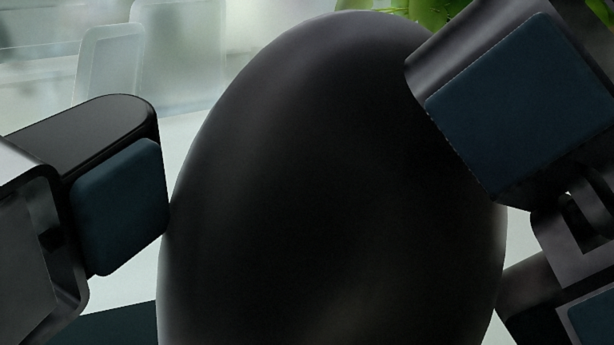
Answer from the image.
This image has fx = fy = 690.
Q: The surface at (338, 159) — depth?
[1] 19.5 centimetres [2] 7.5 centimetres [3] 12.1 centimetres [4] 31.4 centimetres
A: [3]
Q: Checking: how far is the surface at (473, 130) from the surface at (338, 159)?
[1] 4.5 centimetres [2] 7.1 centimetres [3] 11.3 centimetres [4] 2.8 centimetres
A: [4]
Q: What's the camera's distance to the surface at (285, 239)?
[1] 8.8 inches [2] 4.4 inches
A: [2]
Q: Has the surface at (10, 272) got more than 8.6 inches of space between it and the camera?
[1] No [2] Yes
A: [1]
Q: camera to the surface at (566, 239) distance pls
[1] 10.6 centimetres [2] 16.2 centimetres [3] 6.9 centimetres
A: [1]
